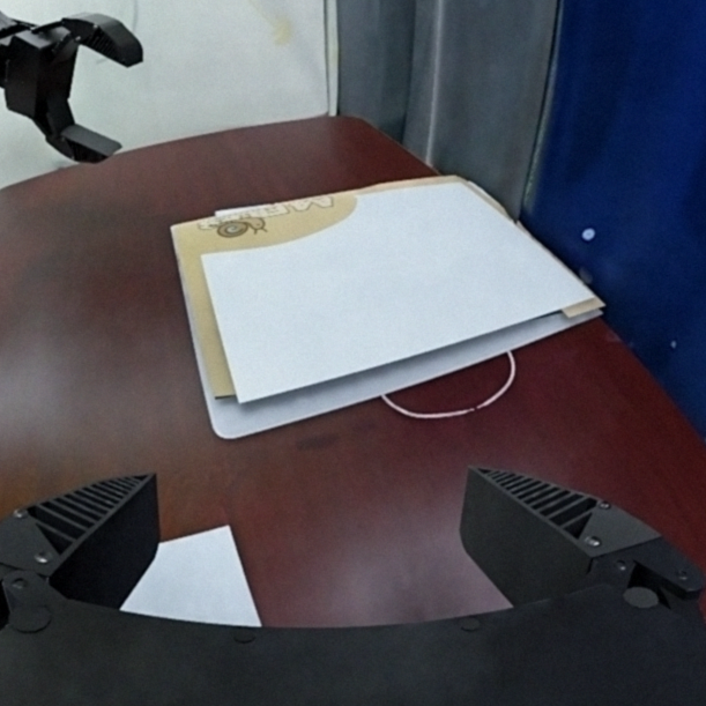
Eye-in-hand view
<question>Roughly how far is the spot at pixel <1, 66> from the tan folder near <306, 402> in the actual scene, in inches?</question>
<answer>16.0</answer>
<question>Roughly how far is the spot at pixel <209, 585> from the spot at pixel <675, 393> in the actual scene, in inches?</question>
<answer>13.3</answer>
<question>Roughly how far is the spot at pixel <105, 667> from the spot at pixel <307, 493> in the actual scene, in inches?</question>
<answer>7.7</answer>
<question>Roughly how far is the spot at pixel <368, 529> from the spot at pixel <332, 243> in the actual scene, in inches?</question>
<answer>9.0</answer>
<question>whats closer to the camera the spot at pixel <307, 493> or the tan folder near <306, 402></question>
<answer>spot at pixel <307, 493></answer>
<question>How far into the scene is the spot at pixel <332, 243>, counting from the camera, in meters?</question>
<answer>0.349</answer>
